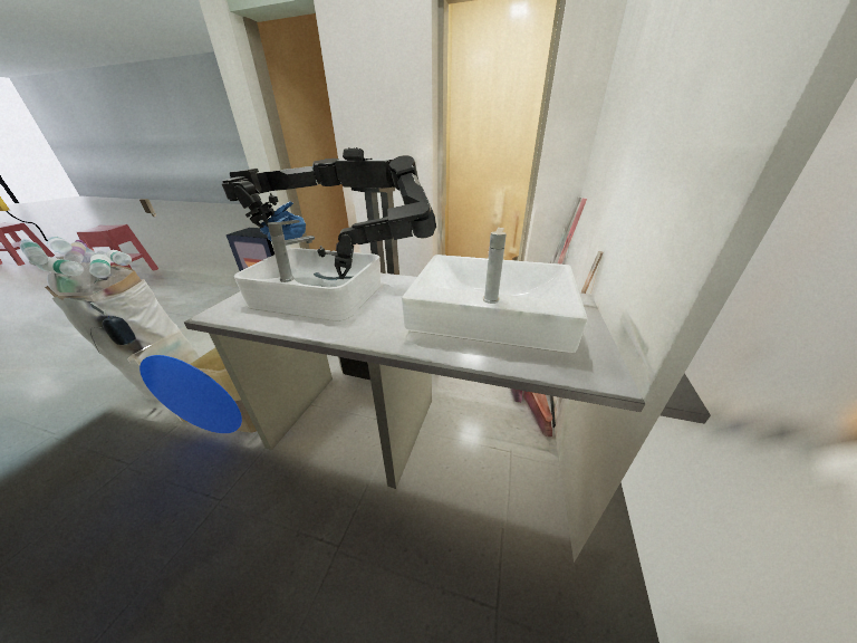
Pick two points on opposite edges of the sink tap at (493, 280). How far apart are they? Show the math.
Real size ≈ 16.1 cm
Opposite edges: (491, 303), (496, 249)
Size in pixels = √((496 − 491)² + (303 − 249)²) = 54 px
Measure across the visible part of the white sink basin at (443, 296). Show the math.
Real size ≈ 52.6 cm
Opposite edges: (409, 287), (584, 311)
Size in pixels = √((584 − 409)² + (311 − 287)²) = 177 px
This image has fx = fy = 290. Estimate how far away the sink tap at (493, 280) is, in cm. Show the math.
Distance from the camera = focal length × real size / size in pixels = 290 × 16.1 / 54 = 86.5 cm
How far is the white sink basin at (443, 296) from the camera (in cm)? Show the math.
Distance from the camera = focal length × real size / size in pixels = 290 × 52.6 / 177 = 86.2 cm
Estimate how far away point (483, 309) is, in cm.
85.8
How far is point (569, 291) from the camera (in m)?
0.951
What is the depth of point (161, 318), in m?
1.651
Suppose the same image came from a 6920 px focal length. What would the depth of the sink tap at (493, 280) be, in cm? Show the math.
Distance from the camera = focal length × real size / size in pixels = 6920 × 16.1 / 54 = 2063.2 cm
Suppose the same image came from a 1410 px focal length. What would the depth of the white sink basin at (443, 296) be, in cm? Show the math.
Distance from the camera = focal length × real size / size in pixels = 1410 × 52.6 / 177 = 419.0 cm
